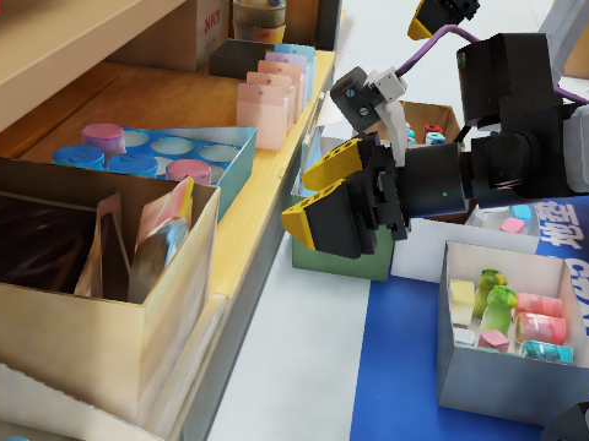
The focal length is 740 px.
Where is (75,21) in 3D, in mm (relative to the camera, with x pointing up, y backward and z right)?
(90, -333, -99)

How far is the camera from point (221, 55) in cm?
111.3

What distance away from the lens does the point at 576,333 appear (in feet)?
2.424

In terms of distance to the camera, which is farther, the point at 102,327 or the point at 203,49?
the point at 203,49

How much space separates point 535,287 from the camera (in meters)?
0.840

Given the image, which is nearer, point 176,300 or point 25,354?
point 25,354

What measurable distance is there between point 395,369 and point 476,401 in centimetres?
8.8

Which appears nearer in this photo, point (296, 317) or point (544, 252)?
point (296, 317)

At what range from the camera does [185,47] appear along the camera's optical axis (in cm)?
111.4

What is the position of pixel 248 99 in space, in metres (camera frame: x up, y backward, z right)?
(0.141, -0.866, -0.054)

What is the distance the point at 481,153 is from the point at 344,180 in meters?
0.106

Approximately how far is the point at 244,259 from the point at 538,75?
289mm

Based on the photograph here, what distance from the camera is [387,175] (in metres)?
0.558

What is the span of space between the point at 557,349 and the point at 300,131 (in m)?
0.408

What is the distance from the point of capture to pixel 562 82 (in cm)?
165.8

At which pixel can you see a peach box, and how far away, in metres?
(258,99), 0.864 metres

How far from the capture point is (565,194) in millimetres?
475

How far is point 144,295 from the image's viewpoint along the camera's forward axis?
487 millimetres
